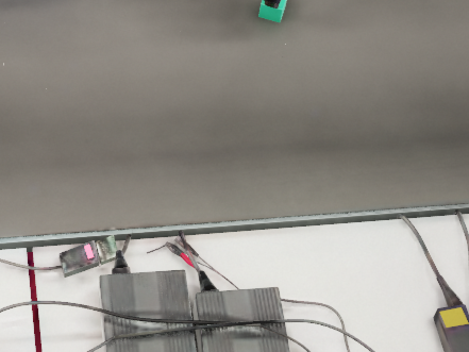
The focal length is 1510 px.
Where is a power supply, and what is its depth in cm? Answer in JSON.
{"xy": [270, 301], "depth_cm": 204.0}
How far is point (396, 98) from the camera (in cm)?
228.4
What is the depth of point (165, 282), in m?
2.054
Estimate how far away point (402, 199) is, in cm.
218.2
